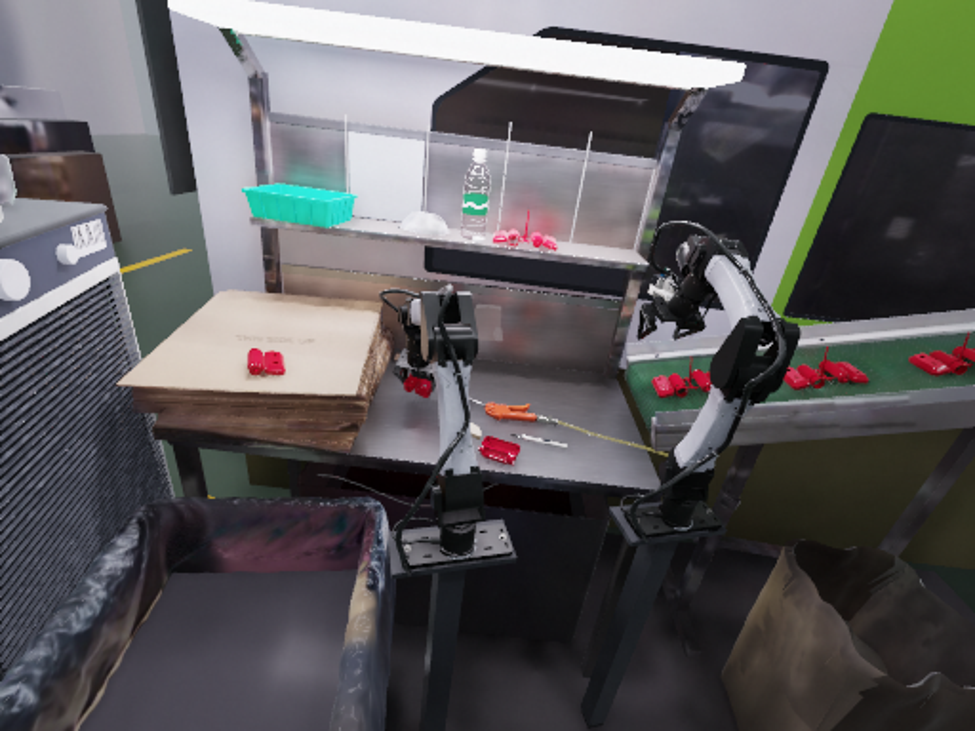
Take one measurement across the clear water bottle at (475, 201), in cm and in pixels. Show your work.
Real span ≈ 20.0 cm
Edge pixels: (472, 237), (479, 158)
Span in pixels = √((479 − 472)² + (237 − 158)²) = 79 px
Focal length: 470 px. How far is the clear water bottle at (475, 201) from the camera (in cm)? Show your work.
Distance = focal length × real span / span in pixels = 470 × 20.0 / 79 = 119.0 cm
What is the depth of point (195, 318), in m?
1.223
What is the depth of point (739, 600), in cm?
173.7
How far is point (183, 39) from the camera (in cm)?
126.4
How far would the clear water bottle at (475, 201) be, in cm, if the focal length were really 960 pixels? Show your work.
Distance = focal length × real span / span in pixels = 960 × 20.0 / 79 = 243.0 cm
